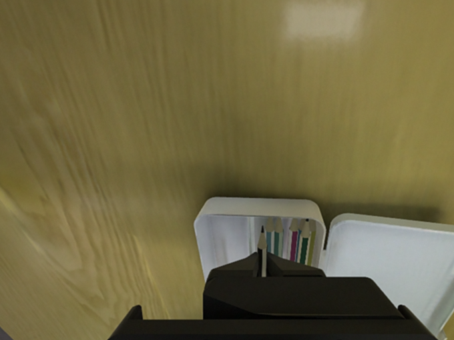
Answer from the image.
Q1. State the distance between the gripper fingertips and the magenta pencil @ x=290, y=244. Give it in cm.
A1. 2.5 centimeters

